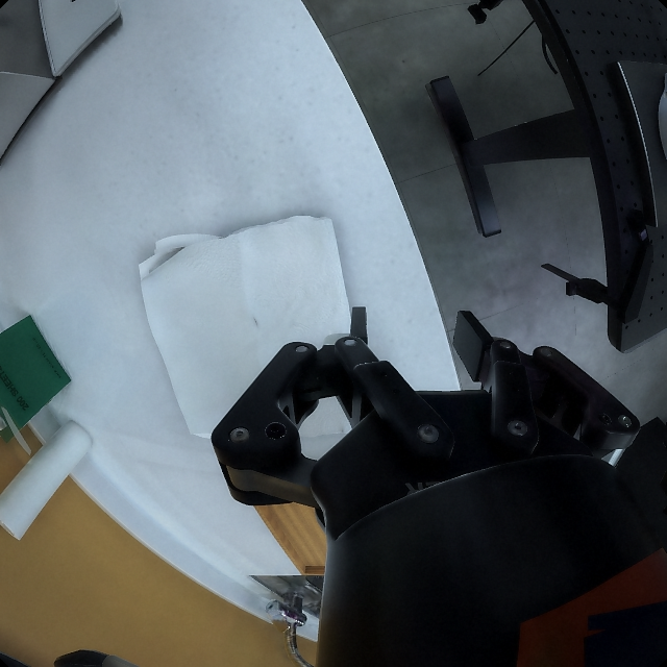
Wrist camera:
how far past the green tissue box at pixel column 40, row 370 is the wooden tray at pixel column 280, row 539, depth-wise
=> About 11.6 cm further away.
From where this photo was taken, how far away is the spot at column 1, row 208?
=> Roughly 24.1 cm from the viewpoint.
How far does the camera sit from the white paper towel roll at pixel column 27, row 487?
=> The white paper towel roll at pixel column 27, row 487 sits about 25.7 cm away.
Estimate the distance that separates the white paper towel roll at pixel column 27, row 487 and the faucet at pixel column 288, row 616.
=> Estimated: 64.2 cm.
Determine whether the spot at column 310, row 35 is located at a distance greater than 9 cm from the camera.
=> yes
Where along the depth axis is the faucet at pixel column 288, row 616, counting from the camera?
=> The depth is 55.9 cm.
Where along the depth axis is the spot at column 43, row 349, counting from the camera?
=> I'd say 31.4 cm.
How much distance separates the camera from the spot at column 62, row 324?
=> The depth is 30.8 cm.
